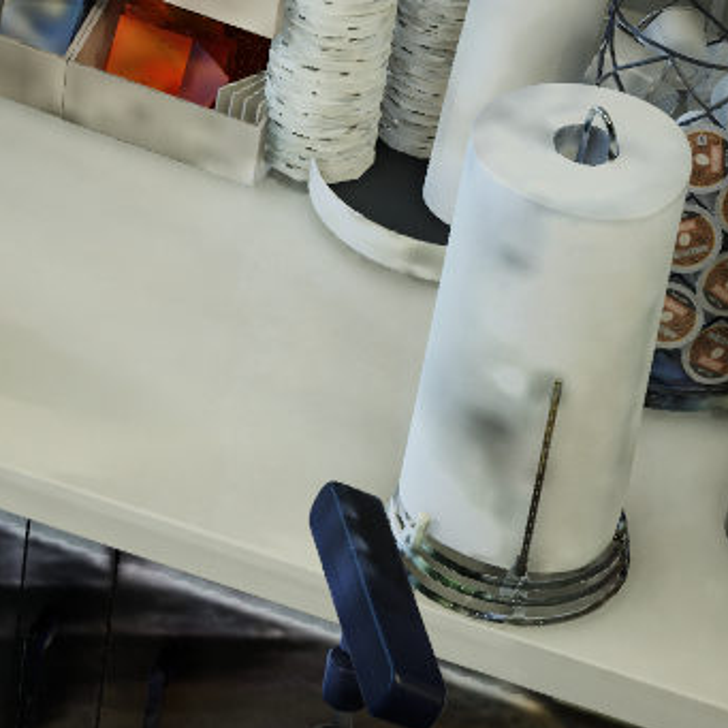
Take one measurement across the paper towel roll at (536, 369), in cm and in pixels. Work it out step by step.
Physical span ≈ 31.7 cm
Endpoints: (497, 565), (593, 85)
Span in the image = √((593 - 497)² + (565 - 85)²) = 490 px
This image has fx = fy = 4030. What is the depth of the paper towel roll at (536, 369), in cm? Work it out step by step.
Depth = focal length × physical span / span in the image = 4030 × 31.7 / 490 = 260.7 cm
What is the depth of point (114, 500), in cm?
269.6
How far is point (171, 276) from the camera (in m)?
2.905
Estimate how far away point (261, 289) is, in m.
2.903
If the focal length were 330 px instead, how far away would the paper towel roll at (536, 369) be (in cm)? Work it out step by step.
Depth = focal length × physical span / span in the image = 330 × 31.7 / 490 = 21.3 cm
